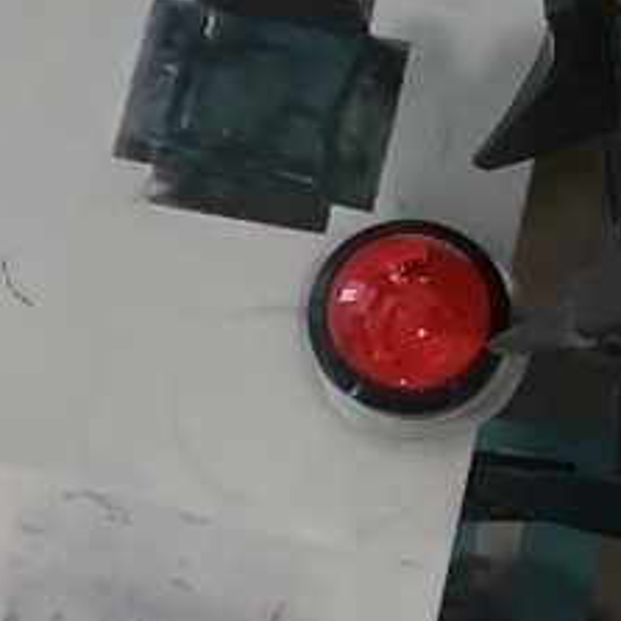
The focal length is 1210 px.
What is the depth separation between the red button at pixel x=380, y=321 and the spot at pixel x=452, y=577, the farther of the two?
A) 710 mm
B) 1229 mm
A)
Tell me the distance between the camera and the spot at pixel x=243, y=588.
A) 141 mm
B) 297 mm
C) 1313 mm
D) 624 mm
D)
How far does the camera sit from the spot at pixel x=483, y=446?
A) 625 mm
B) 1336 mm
B)
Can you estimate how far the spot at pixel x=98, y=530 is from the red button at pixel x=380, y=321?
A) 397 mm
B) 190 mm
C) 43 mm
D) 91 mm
B)
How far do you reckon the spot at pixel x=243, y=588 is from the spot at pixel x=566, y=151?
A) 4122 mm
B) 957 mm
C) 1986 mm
B)
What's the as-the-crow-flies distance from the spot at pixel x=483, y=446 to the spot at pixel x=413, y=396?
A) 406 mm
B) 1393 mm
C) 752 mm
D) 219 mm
C)
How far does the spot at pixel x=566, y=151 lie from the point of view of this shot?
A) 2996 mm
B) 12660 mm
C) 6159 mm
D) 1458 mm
D)
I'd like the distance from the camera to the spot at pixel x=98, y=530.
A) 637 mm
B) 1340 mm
A)
